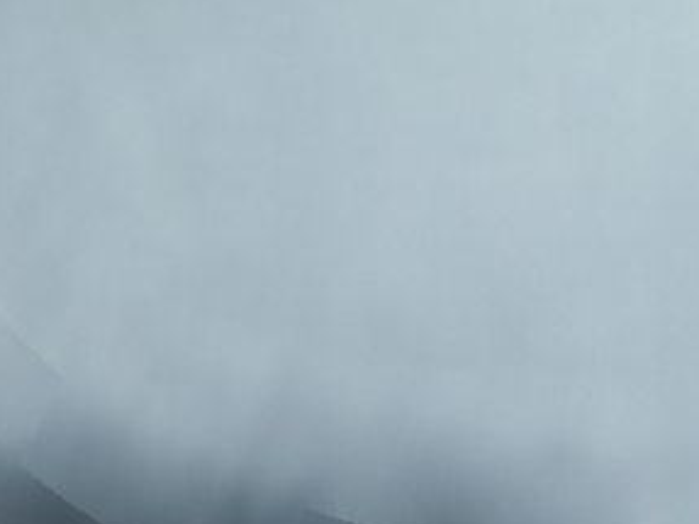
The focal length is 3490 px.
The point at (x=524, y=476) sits 26.2 cm from the camera.
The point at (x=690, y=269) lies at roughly 26.3 cm from the camera.
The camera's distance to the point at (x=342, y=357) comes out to 26.5 cm.
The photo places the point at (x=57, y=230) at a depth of 27.6 cm.
